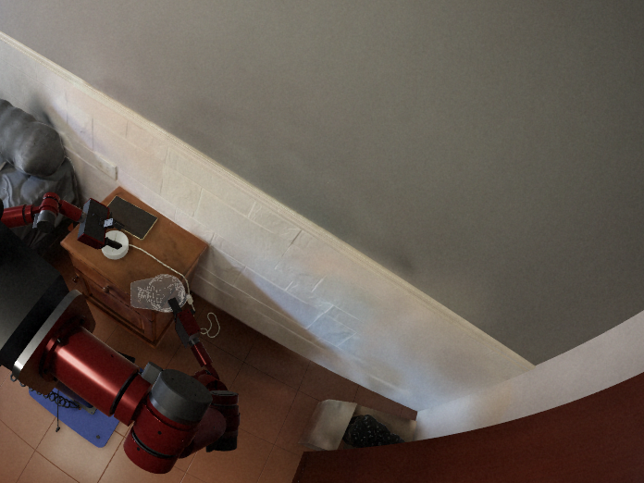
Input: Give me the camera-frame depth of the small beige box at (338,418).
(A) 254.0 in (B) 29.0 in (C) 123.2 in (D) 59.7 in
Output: D
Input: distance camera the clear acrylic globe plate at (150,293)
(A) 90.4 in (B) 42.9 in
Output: B
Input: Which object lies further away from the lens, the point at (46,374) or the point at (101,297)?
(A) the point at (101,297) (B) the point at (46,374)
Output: A
